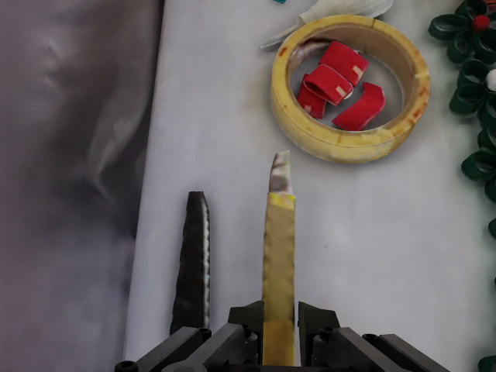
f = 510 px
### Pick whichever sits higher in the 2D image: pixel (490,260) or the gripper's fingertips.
pixel (490,260)

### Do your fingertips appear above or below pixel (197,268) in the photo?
below

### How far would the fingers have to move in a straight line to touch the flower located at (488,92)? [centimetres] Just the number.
18.7

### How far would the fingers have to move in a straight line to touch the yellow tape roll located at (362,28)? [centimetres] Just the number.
17.9

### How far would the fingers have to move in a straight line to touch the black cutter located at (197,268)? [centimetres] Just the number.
5.4

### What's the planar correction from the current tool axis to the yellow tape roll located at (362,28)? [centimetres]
5.3 to the right, 14.6 up

